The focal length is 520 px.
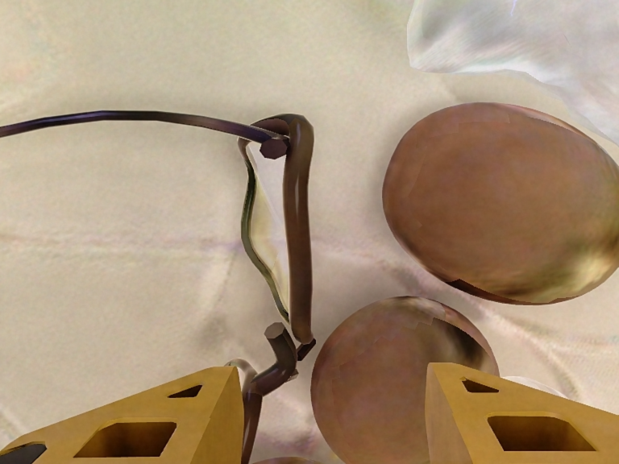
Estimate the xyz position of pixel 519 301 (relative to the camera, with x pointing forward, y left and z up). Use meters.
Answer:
(0.160, -0.065, -0.022)

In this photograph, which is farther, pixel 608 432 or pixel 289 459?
pixel 289 459

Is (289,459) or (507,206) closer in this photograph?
(507,206)

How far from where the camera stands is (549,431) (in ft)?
0.232

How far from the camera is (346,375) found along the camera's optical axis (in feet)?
0.497

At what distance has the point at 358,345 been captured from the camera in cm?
15.4

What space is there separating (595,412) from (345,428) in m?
0.093

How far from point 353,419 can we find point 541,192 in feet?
0.273

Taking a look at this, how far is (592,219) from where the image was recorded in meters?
0.146

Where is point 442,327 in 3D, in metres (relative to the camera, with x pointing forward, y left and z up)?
(0.154, -0.040, -0.029)

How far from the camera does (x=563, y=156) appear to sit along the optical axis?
14.4cm

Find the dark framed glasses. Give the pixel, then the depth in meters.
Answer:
(283,192), 0.132 meters

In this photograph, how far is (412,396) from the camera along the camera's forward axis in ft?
0.478

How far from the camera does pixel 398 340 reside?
0.494 ft

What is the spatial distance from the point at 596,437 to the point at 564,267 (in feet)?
0.314

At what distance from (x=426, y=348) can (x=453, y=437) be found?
8.1 centimetres

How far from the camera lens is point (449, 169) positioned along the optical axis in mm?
142
